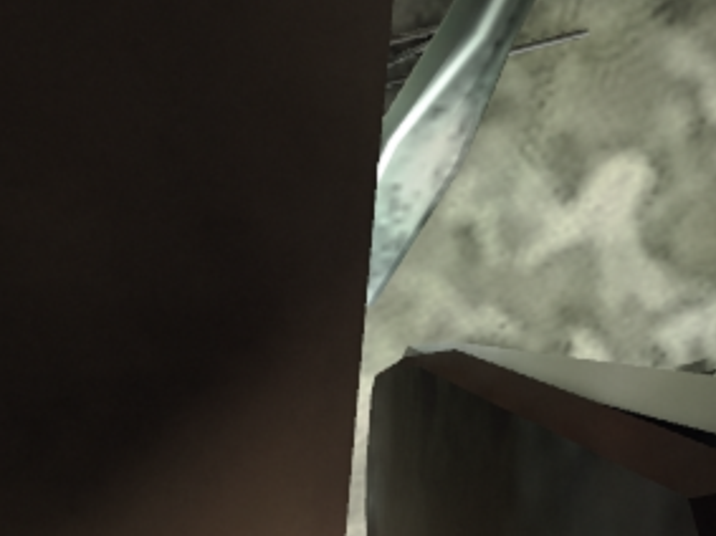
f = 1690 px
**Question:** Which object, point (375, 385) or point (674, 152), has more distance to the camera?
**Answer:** point (674, 152)

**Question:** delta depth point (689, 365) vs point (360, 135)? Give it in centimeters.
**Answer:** 7.2

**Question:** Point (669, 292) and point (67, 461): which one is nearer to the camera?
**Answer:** point (67, 461)

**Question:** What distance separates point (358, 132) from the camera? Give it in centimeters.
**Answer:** 8.4

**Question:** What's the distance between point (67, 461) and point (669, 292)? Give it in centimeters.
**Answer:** 8.7

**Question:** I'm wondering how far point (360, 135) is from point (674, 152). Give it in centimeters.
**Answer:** 6.7

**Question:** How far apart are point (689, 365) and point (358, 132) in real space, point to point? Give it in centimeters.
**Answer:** 8.0

